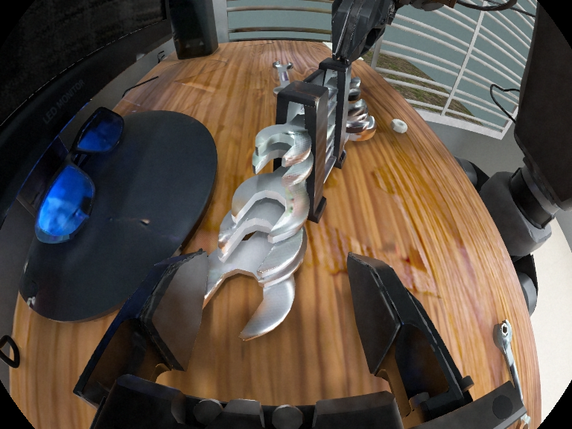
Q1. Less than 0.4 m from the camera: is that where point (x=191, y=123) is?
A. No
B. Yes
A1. B

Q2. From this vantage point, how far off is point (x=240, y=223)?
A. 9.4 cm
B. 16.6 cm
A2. A

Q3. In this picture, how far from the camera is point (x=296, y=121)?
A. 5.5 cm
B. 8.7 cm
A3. B

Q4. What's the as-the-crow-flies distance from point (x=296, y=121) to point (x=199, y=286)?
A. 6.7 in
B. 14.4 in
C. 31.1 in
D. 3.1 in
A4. D

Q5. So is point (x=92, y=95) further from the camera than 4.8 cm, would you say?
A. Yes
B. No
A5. A

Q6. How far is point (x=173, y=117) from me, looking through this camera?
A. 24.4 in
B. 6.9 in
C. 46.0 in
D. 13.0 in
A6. B

